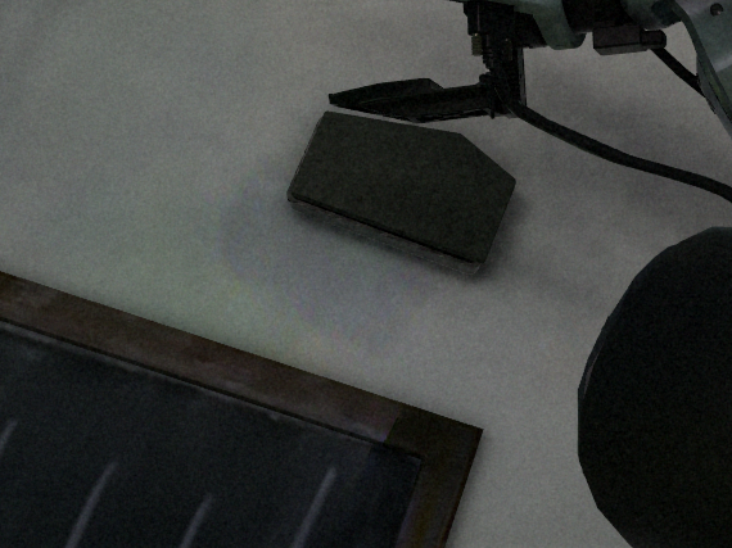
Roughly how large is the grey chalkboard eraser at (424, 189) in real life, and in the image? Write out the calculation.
Real span ≈ 10.9 cm
Edges: (306, 146), (502, 218)
Apparent span = √((502 - 306)² + (218 - 146)²) = 209 px
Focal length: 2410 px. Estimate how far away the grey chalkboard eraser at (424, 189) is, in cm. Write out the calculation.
Distance from the camera = focal length × real span / apparent span = 2410 × 10.9 / 209 = 125.7 cm
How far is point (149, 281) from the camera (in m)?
1.265
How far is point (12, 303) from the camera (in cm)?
125.2
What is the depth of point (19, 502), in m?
1.212
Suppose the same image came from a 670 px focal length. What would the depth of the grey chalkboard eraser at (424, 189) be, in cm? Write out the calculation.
Distance from the camera = focal length × real span / apparent span = 670 × 10.9 / 209 = 34.9 cm
